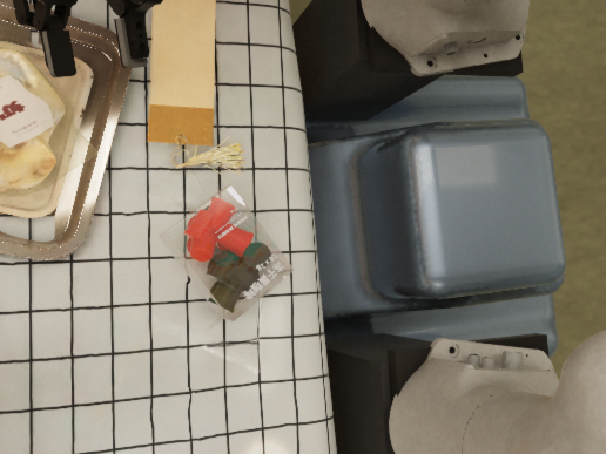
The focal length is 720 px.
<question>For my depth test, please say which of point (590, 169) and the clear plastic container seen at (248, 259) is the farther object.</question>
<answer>Point (590, 169).</answer>
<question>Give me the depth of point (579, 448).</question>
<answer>496 millimeters.</answer>
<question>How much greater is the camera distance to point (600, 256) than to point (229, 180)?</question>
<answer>990 millimeters.</answer>
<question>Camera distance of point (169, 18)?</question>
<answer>786 millimeters.</answer>
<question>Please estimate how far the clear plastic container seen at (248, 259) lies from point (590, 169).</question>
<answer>1350 millimeters.</answer>
